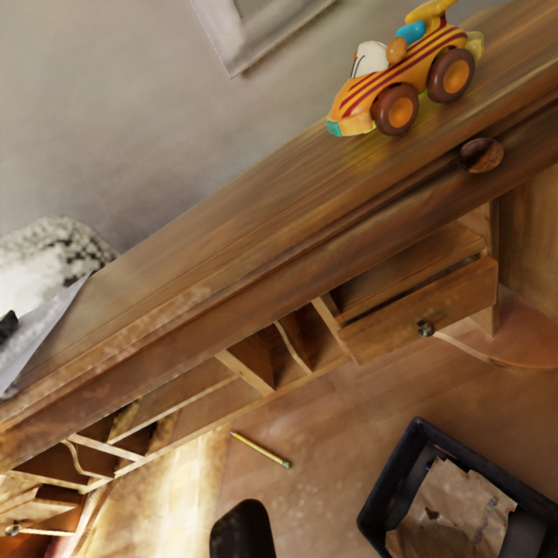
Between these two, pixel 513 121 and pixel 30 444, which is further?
pixel 30 444

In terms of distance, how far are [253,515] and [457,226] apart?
378 millimetres

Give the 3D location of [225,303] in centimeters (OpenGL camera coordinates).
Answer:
(-5.3, -2.5, -25.4)

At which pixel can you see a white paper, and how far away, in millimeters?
(47, 316), 391 millimeters

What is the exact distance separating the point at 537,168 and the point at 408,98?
118 mm

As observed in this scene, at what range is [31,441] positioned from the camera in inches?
11.51

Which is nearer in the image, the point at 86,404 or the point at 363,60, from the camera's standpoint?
the point at 363,60

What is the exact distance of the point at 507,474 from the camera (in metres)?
0.308

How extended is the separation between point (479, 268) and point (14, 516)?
835 millimetres

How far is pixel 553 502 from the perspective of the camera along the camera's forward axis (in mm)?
279

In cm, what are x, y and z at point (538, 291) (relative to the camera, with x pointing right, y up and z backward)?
(41.6, -2.1, -41.3)

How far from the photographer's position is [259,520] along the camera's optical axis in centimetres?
16.5

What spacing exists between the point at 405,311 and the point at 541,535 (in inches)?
11.67

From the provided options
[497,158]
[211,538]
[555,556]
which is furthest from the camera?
[555,556]

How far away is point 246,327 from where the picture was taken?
245 mm

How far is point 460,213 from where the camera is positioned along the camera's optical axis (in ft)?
0.698

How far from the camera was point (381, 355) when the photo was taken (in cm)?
37.2

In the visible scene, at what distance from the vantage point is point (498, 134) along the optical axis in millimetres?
211

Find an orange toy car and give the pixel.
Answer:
(411, 70)
